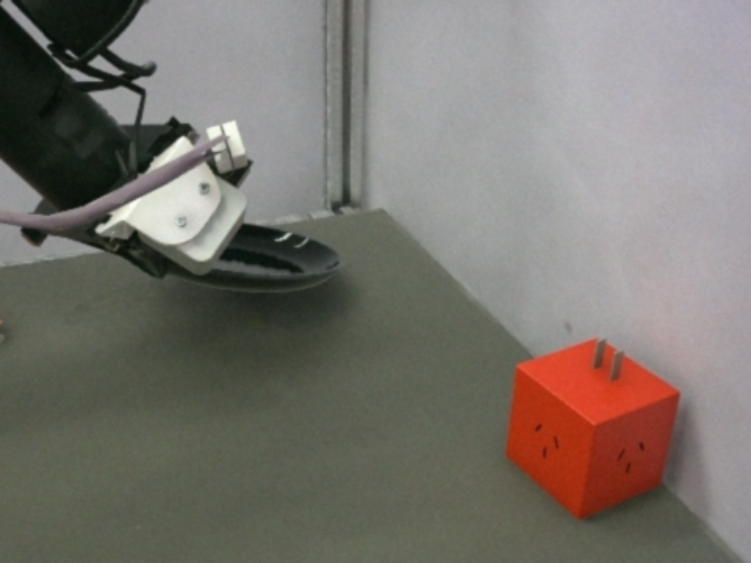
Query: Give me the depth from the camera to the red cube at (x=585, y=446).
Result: about 47.1 cm
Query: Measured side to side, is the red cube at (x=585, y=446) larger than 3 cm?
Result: yep
